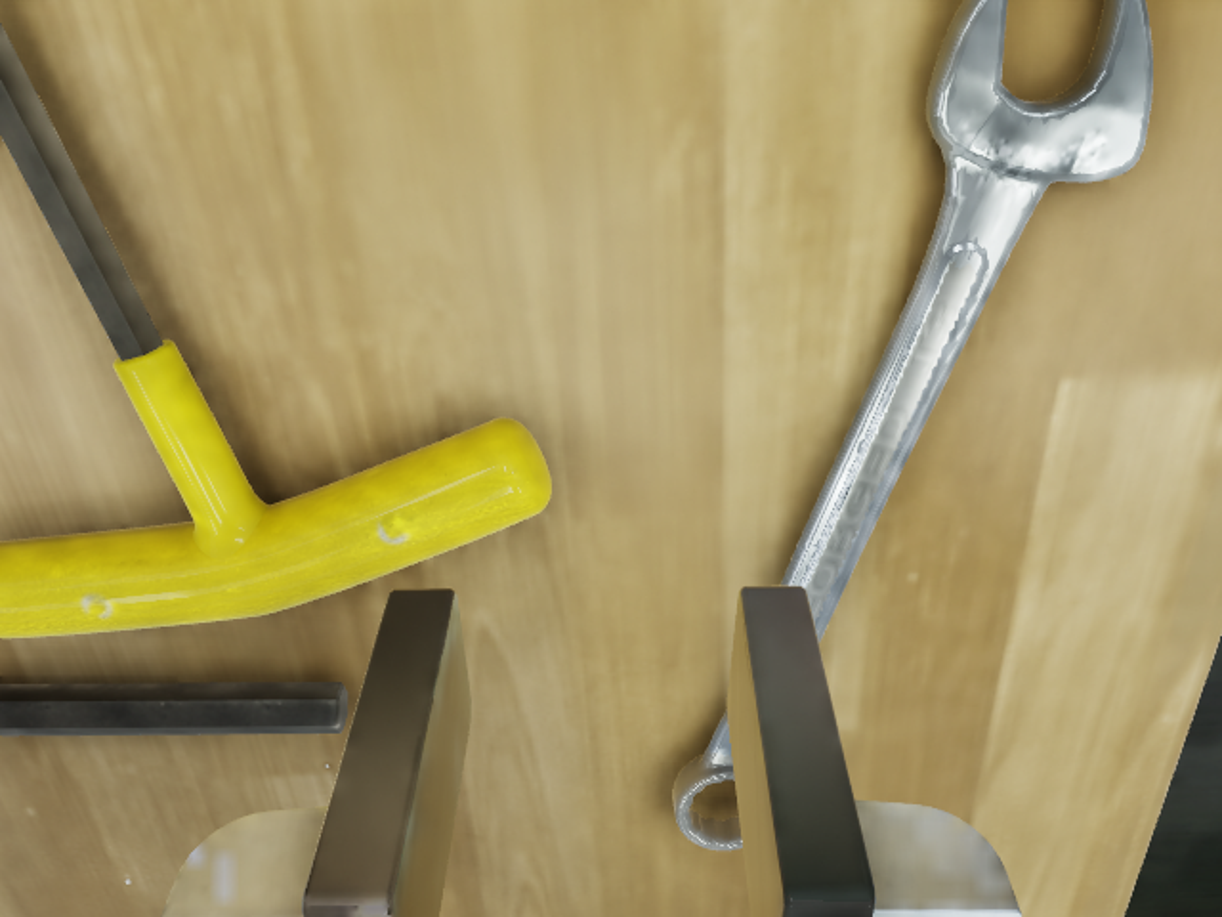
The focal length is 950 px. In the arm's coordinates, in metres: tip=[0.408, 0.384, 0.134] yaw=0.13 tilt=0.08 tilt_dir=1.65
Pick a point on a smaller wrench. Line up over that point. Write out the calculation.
Smaller wrench: at (1089, 136)
Where the gripper would land: (601, 431)
Error right in the image ~ 0.067 m
Error up in the image ~ 0.048 m
Image right, in the arm's axes = (cos(yaw), sin(yaw)) = (cos(0.13), sin(0.13)) = (0.992, 0.130)
Image up, in the arm's axes = (-sin(yaw), cos(yaw)) = (-0.130, 0.992)
Move = error right * image right + error up * image up = 0.067 * (0.992, 0.130) + 0.048 * (-0.130, 0.992) = (0.060, 0.056) m
New position = tip + move = (0.408, 0.384) + (0.060, 0.056) = (0.468, 0.440) m
Distance to move = sqrt(0.060**2 + 0.056**2) = 0.082 m
Lined up before the move (within 0.02 m)? 0.082 >= 0.02, so no
